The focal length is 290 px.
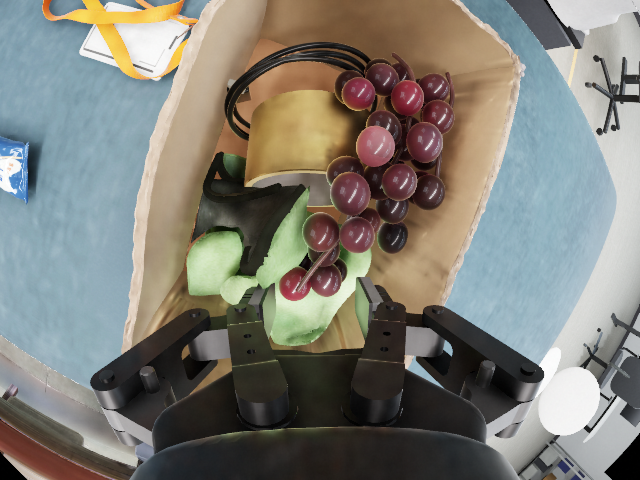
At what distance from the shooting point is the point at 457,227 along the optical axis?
13.3 cm

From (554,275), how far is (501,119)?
450 mm

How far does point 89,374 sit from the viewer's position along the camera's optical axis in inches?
9.92

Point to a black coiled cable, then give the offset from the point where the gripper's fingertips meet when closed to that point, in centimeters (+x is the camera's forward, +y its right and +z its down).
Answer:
(241, 90), offset (-0.9, -4.2, -11.6)

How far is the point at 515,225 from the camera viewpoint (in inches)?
13.22

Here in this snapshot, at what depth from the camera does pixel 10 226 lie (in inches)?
7.28

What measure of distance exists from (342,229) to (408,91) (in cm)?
7.6

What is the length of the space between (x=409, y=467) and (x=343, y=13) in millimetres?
190

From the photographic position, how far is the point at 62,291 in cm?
22.1

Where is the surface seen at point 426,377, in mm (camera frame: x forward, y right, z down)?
(375, 155, 200)

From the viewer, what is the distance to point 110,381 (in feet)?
0.200

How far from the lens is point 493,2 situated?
0.780 feet

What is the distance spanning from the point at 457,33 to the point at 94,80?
0.282m

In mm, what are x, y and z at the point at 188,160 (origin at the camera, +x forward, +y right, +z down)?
(132, -65, -39)

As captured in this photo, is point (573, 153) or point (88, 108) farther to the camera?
point (573, 153)

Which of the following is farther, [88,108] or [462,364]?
[88,108]

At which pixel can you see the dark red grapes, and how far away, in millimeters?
(328,272), 159 millimeters

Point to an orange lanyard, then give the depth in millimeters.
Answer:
(102, 18), 152 millimeters

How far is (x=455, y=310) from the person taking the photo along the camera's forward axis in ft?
1.140

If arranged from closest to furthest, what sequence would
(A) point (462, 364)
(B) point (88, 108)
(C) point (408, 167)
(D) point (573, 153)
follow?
1. (A) point (462, 364)
2. (C) point (408, 167)
3. (B) point (88, 108)
4. (D) point (573, 153)
